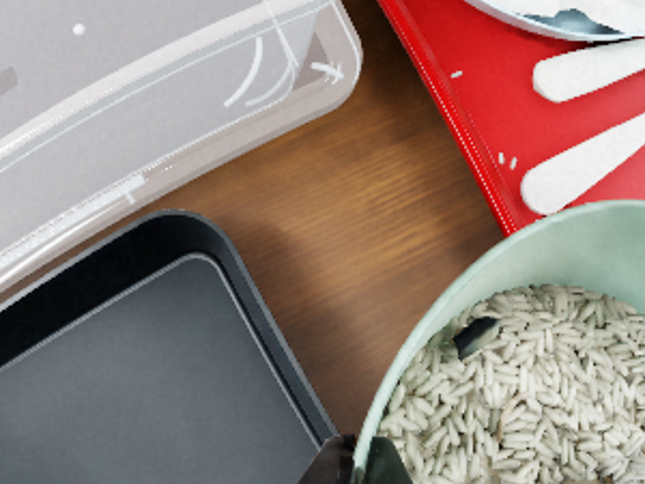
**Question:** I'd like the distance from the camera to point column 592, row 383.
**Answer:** About 4.8 inches.

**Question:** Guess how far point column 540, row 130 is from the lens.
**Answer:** About 9.5 inches.

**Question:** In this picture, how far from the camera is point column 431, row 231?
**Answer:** About 9.3 inches.

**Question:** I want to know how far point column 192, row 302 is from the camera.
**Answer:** About 8.8 inches.

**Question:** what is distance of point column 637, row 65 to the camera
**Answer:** About 9.4 inches.

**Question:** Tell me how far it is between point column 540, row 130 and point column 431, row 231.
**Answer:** About 2.8 inches.

